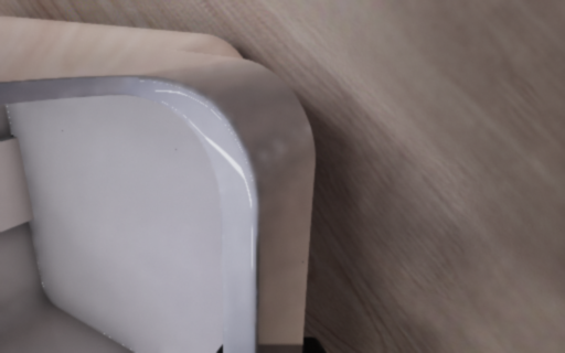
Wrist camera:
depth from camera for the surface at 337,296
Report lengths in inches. About 5.3 inches.
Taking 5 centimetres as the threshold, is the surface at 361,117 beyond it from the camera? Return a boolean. True
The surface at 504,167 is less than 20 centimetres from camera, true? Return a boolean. True
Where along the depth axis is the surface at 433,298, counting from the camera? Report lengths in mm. Approximately 119 millimetres.
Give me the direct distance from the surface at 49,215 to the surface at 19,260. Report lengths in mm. It comes to 28 millimetres.
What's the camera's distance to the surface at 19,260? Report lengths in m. I'd say 0.200 metres.
